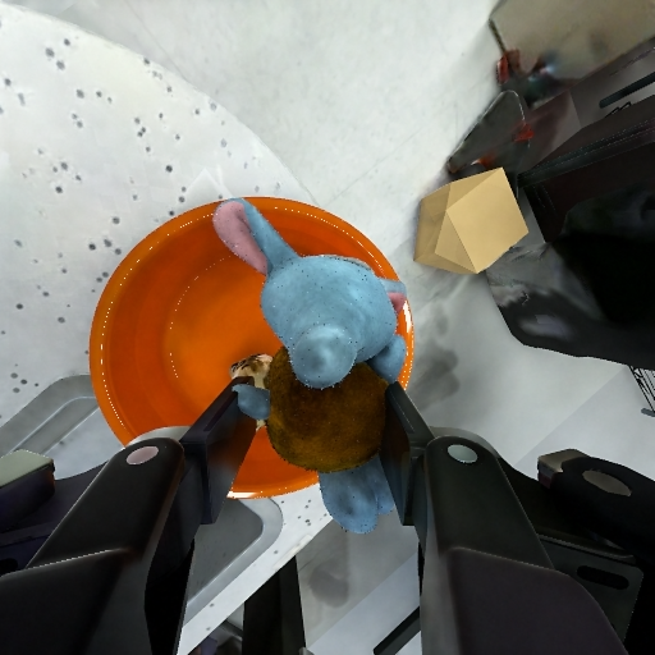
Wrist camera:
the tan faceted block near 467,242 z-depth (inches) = 25.0
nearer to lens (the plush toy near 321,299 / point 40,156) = plush toy near 321,299
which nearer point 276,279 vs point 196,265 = point 276,279
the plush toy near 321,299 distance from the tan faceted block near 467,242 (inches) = 27.4
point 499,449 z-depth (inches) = 40.3
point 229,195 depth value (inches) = 6.2
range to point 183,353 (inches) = 6.5
